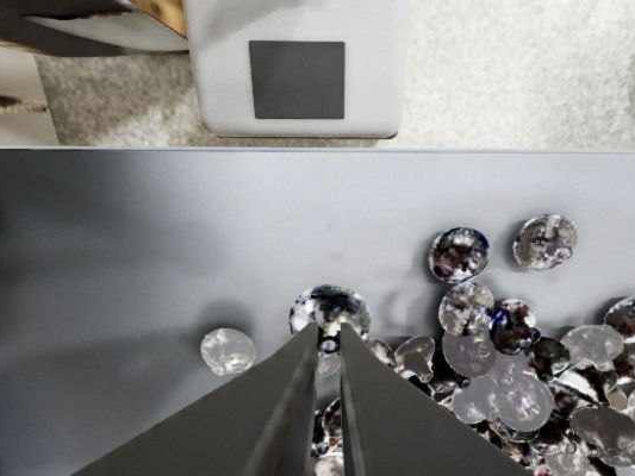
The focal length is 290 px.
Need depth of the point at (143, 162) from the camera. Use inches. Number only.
5.6
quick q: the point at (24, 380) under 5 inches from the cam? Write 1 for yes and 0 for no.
0
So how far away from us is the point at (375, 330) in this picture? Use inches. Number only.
6.5
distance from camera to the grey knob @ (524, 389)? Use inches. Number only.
5.9
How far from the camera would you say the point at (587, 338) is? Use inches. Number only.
5.8
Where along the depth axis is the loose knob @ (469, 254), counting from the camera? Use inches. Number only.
5.2
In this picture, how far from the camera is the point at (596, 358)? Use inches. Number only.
5.6
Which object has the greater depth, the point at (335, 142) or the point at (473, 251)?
point at (335, 142)
